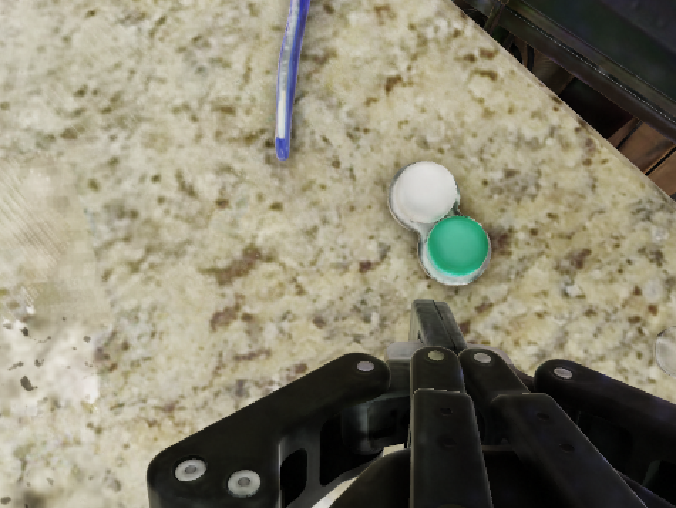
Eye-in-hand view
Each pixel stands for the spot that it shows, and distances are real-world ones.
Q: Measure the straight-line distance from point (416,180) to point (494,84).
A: Taking depth into account, point (416,180) and point (494,84) are 7.8 centimeters apart.
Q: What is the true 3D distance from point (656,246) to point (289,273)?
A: From point (656,246) to point (289,273) it is 19.3 centimeters.
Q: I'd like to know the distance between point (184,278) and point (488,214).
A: Point (184,278) and point (488,214) are 16.2 centimeters apart.
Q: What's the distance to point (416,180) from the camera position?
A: Point (416,180) sits 25.0 centimeters from the camera.
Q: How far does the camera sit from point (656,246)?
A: The range from the camera to point (656,246) is 25.7 centimeters.
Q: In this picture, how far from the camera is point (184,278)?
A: Relative to the camera, point (184,278) sits at a depth of 25.8 centimeters.
